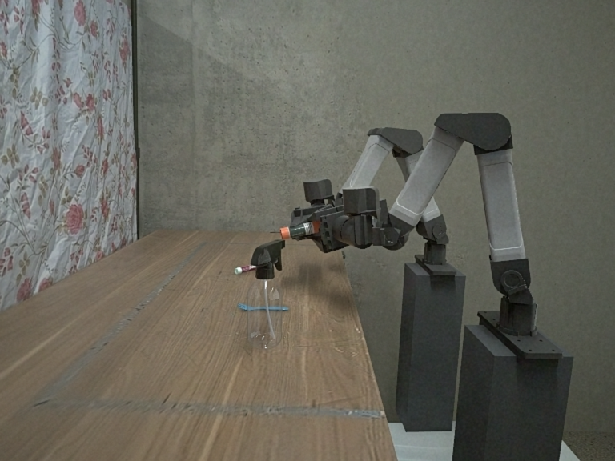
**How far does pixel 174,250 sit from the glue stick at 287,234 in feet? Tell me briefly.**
They're about 1.9 ft apart.

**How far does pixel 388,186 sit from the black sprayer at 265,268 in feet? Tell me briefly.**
They're about 3.8 ft apart.

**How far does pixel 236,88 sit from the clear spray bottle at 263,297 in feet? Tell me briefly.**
They're about 4.0 ft apart.

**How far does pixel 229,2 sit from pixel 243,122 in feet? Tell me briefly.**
They're about 1.4 ft apart.

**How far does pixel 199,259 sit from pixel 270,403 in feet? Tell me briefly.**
They're about 2.7 ft apart.

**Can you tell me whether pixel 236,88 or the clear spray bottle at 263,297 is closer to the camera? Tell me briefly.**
The clear spray bottle at 263,297 is closer.

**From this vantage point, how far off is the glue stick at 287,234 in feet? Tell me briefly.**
I'd estimate 3.4 ft.

